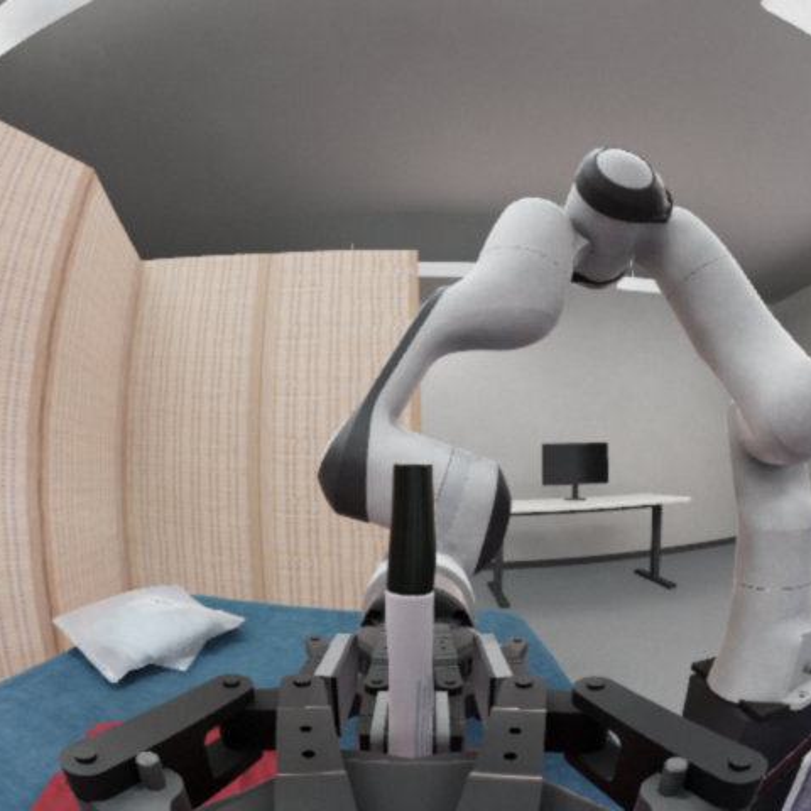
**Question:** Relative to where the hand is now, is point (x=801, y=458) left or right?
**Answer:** Right

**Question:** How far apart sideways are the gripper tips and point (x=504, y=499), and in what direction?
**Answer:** 7.7cm right

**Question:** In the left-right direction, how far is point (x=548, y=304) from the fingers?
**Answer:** 13.2cm right

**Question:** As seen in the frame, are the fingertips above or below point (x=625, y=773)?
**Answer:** Above

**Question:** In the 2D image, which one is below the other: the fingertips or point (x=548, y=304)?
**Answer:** The fingertips

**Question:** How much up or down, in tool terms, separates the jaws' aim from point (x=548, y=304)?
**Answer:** 23.0cm up

